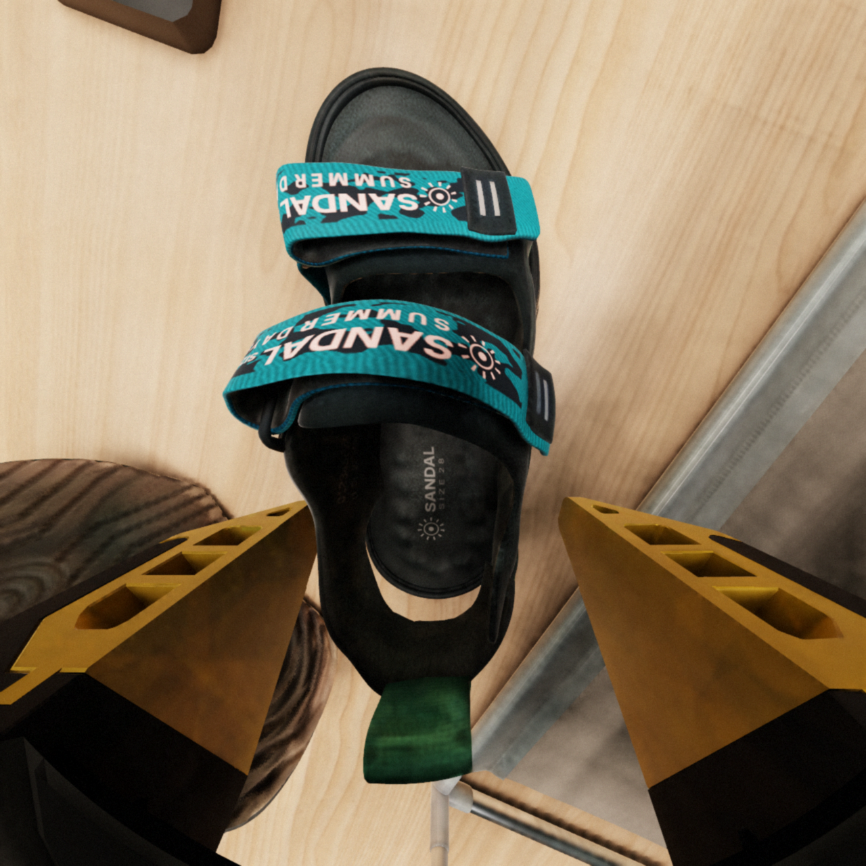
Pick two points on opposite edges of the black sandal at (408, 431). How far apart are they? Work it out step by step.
Real size ≈ 6.3 cm
Endpoints: (224, 388), (530, 460)
Apparent size = sqrt((530 - 224)^2 + (460 - 388)^2) = 314 px
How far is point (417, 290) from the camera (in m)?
0.10
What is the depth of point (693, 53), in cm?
10.3
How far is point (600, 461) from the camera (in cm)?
13.5
